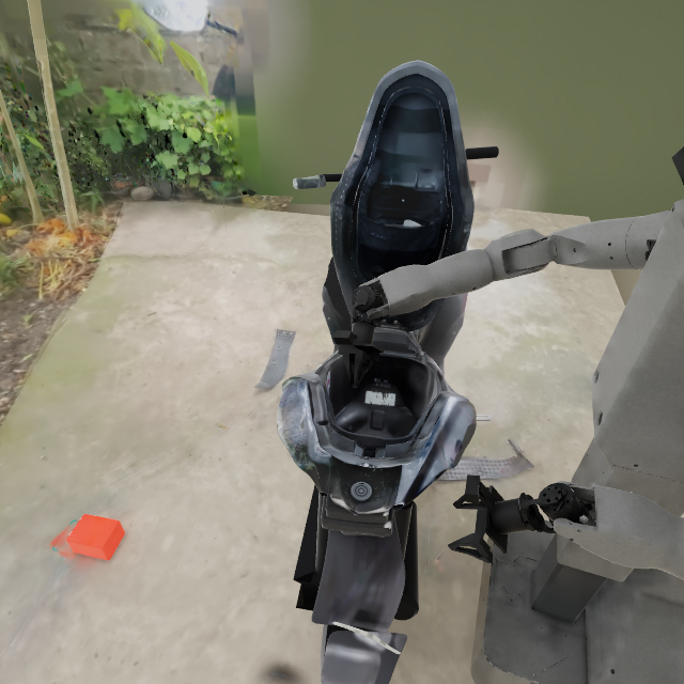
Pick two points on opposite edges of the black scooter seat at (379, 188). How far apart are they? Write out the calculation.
True size: about 40.3 cm
Endpoints: (331, 197), (469, 173)
Size in pixels = sqrt((469 - 331)^2 + (197 - 173)^2) = 140 px
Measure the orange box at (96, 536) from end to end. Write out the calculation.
True size: about 16.5 cm
Endpoints: (72, 530), (119, 542)
Size in pixels = sqrt((119 - 72)^2 + (542 - 530)^2) = 49 px
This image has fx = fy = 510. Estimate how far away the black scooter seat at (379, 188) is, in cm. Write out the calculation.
Depth = focal length * true size / size in pixels = 510 * 40.3 / 140 = 146.8 cm
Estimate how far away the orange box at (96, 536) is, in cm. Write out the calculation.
Depth = focal length * true size / size in pixels = 510 * 16.5 / 49 = 171.7 cm
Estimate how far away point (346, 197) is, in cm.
153.5
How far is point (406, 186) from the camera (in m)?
1.471
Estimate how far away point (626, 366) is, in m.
0.891
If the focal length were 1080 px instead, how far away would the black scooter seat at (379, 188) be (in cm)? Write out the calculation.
Depth = focal length * true size / size in pixels = 1080 * 40.3 / 140 = 310.9 cm
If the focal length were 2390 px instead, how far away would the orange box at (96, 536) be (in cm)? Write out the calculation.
Depth = focal length * true size / size in pixels = 2390 * 16.5 / 49 = 804.8 cm
